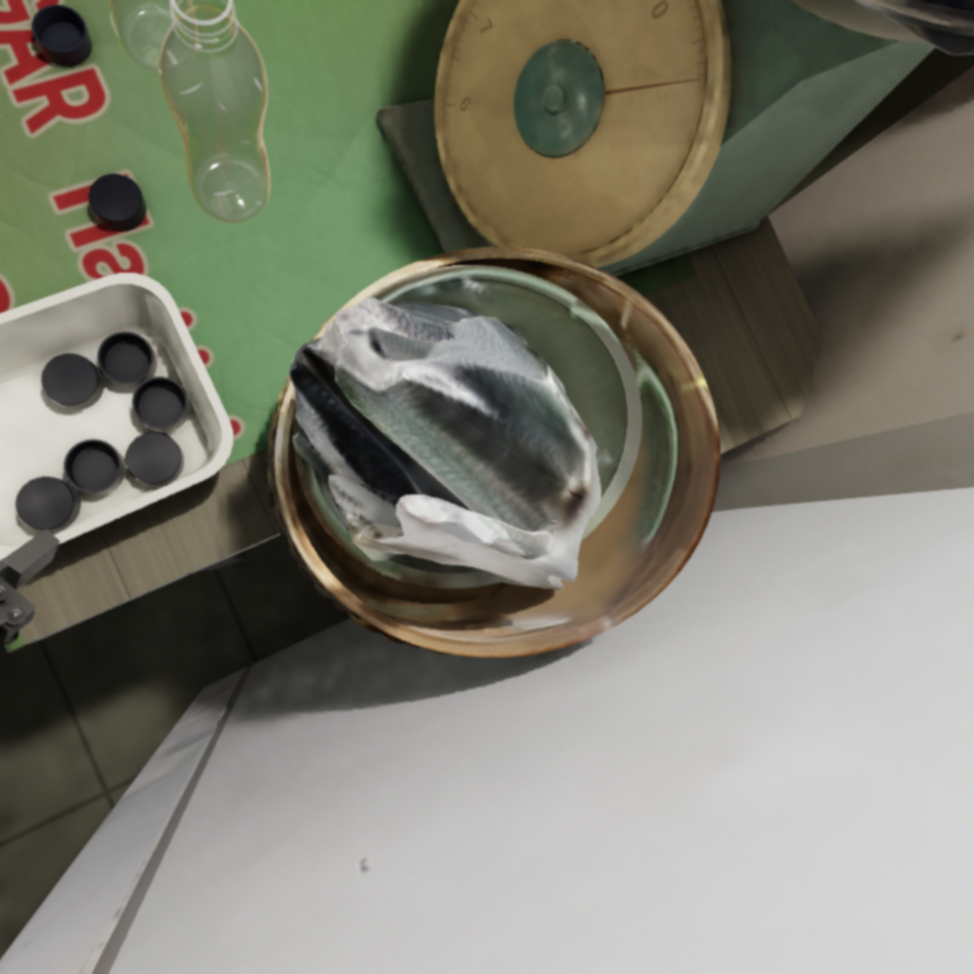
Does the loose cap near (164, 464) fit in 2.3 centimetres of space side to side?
no

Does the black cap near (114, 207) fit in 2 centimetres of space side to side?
no

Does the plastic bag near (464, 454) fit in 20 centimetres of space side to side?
yes

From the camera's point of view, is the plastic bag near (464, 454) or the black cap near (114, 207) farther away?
the black cap

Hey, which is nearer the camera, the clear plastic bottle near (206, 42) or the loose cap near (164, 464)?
the clear plastic bottle

